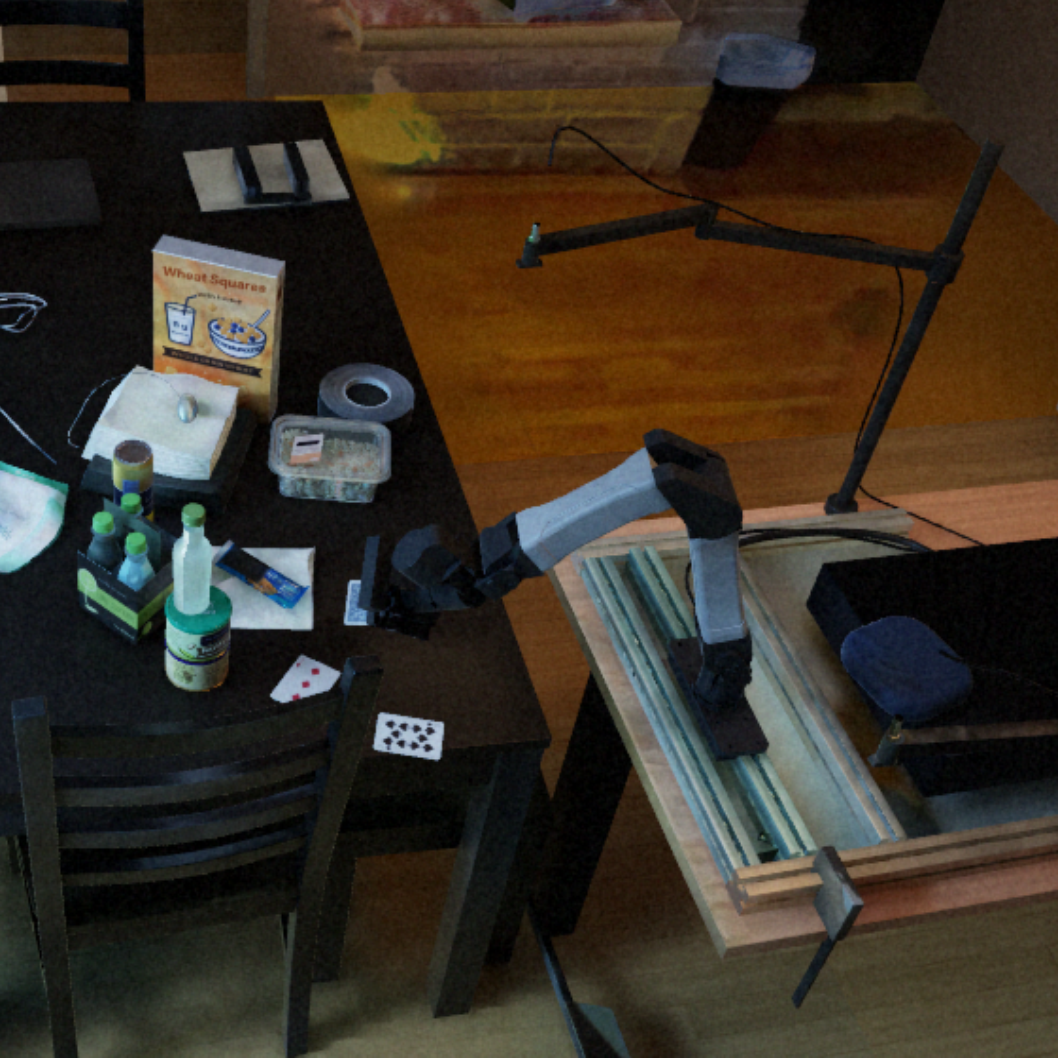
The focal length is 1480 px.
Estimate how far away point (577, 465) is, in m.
3.542
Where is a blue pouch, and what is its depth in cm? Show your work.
Position in the image: (896, 681)
Endpoints: (864, 625), (949, 710)
Apparent span = sqrt((949 - 864)**2 + (710 - 625)**2) = 120 px
True span ~ 15.3 cm
Distance from the camera = focal length * true span / apparent span = 1480 * 15.3 / 120 = 188.7 cm
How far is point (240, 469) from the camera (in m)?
2.308
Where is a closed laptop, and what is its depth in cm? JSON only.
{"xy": [51, 191], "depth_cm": 280.0}
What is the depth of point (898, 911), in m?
1.859
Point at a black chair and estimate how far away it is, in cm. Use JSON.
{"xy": [201, 881], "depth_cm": 209.9}
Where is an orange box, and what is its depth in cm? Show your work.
Position in the image: (201, 339)
Endpoints: (153, 326), (281, 333)
Apparent span = sqrt((281 - 153)**2 + (333 - 326)**2) = 128 px
True span ~ 20.1 cm
Distance from the camera = focal length * true span / apparent span = 1480 * 20.1 / 128 = 232.4 cm
